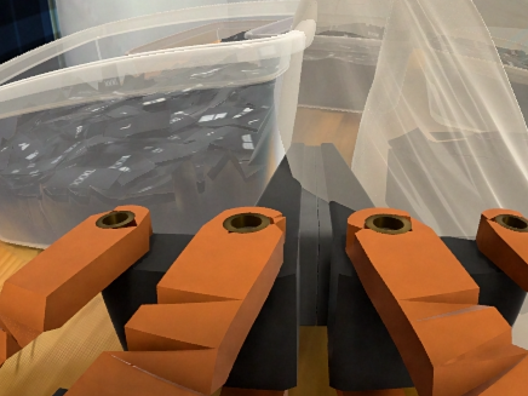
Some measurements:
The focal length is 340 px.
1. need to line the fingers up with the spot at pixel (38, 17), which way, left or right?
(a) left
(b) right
(a)
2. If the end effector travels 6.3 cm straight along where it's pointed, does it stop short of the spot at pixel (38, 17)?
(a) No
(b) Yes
(b)
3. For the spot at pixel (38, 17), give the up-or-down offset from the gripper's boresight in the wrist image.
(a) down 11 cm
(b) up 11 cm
(b)
